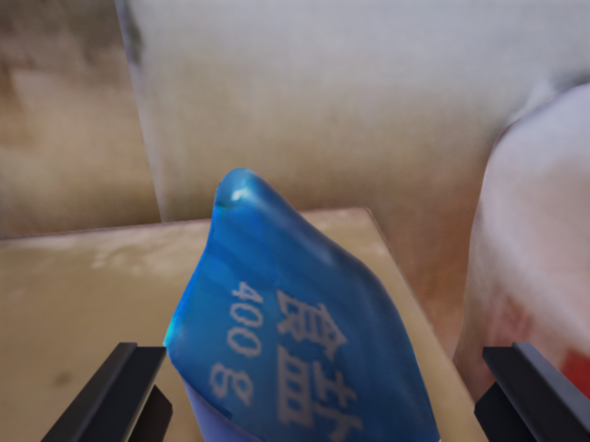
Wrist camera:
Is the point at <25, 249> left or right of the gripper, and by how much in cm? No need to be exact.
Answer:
16 cm to the left
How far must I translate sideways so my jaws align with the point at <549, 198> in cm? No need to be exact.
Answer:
14 cm to the right
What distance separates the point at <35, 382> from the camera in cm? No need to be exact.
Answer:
about 18 cm
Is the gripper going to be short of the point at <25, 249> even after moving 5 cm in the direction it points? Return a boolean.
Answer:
true
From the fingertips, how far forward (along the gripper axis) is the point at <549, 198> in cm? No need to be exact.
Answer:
about 14 cm
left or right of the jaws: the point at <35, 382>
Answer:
left
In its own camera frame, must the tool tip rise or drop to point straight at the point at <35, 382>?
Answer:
down
